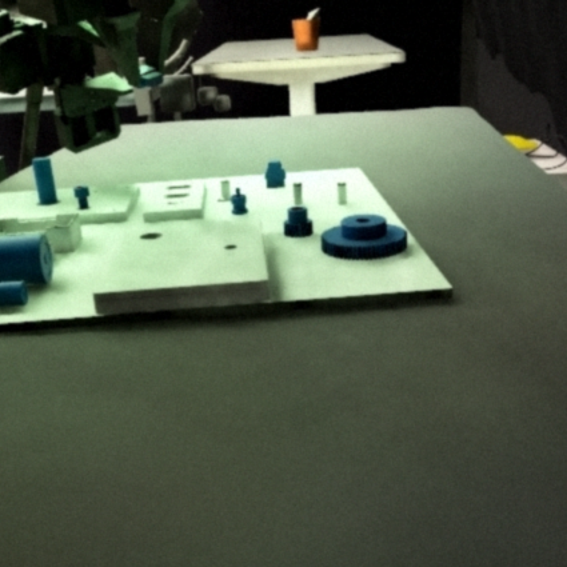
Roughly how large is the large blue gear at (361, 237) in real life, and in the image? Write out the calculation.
Real span ≈ 6.0 cm
Edge pixels: (321, 237), (406, 237)
Span in pixels = 406 - 321 = 85 px
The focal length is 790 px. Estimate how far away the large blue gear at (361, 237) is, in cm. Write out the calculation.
Depth = focal length * real span / span in pixels = 790 * 6.0 / 85 = 55.8 cm
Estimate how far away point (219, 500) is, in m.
0.303
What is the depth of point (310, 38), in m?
2.336
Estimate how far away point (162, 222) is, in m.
0.672
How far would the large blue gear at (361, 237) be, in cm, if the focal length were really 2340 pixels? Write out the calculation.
Depth = focal length * real span / span in pixels = 2340 * 6.0 / 85 = 165.2 cm
